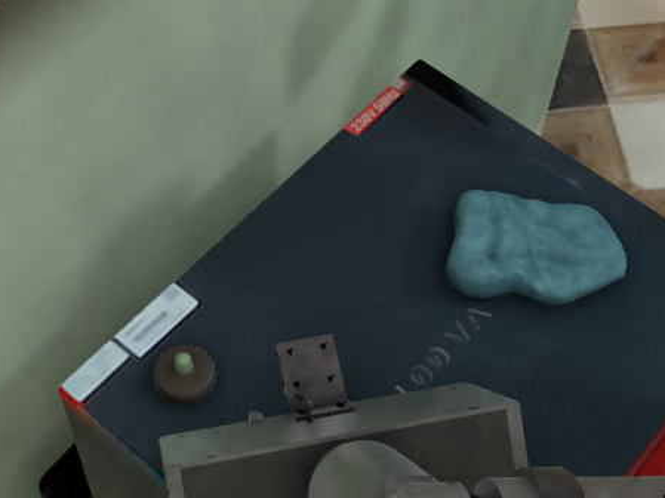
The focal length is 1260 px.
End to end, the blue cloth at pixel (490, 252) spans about 11 centimetres.
